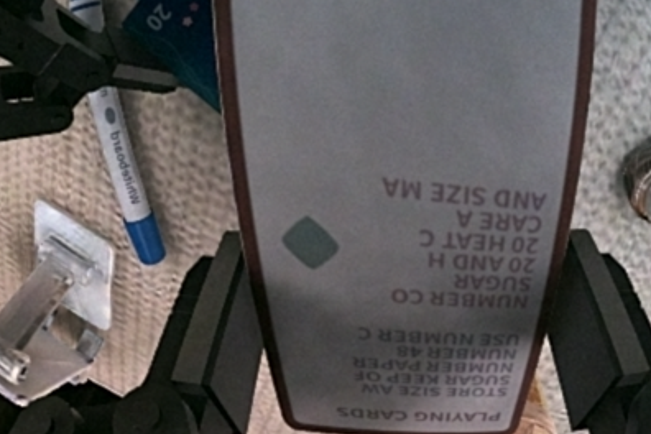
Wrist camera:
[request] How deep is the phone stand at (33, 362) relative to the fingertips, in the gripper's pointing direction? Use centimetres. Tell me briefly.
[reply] 2.3 cm from the fingertips.
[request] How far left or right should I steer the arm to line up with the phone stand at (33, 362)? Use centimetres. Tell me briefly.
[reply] About 20.5 cm to the left, I think.
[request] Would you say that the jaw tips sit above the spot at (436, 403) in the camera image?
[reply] Yes.
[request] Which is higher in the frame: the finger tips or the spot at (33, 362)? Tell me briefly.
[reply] In the frame, the finger tips appear higher than the spot at (33, 362).
